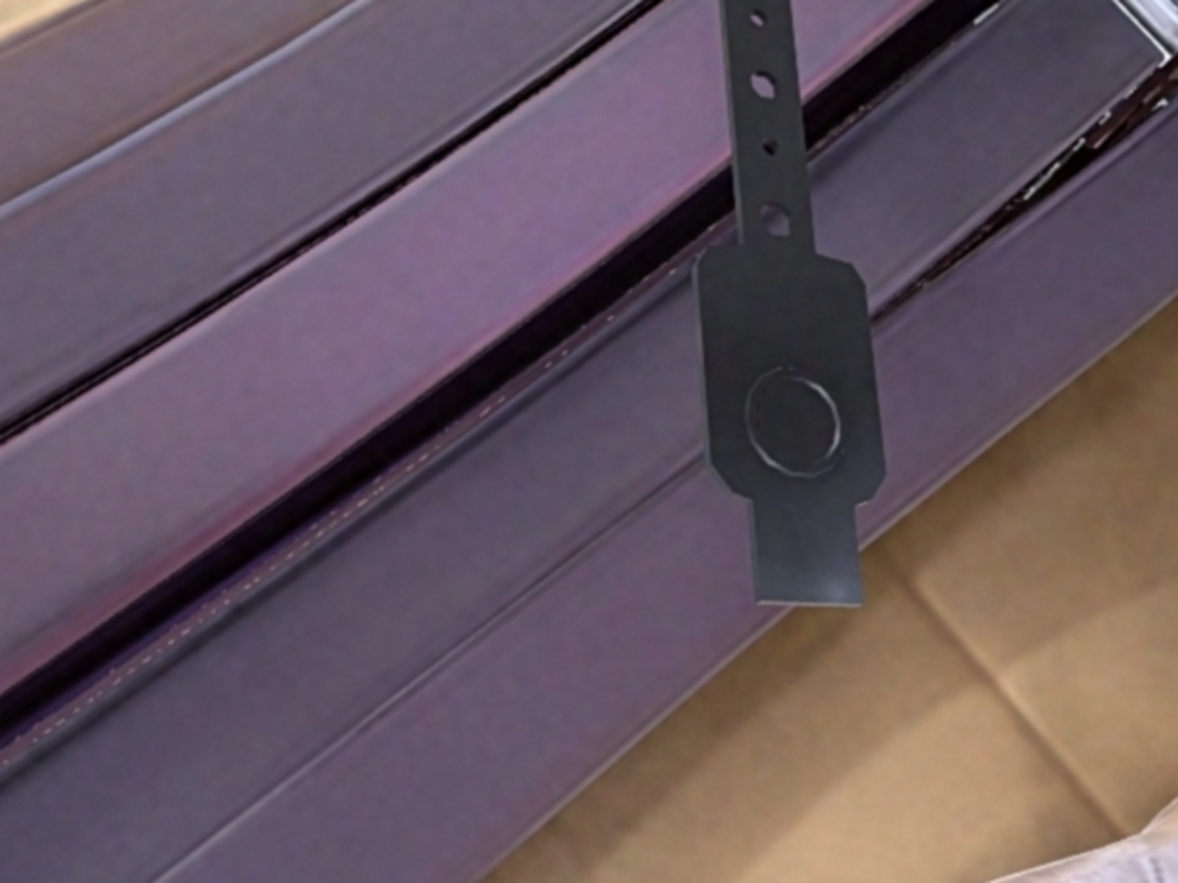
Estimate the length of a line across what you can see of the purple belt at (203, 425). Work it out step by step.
Physical size ~ 3.4 cm
Edge pixels: (152, 351), (260, 509)
Size in the image = sqrt((260 - 152)**2 + (509 - 351)**2) = 191 px
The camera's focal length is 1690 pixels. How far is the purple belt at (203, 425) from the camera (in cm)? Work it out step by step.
Depth = focal length * physical size / size in the image = 1690 * 3.4 / 191 = 30.1 cm
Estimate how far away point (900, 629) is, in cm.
37.6
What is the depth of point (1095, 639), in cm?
39.4
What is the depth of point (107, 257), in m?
0.300
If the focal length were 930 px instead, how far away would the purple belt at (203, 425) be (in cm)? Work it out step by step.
Depth = focal length * physical size / size in the image = 930 * 3.4 / 191 = 16.6 cm
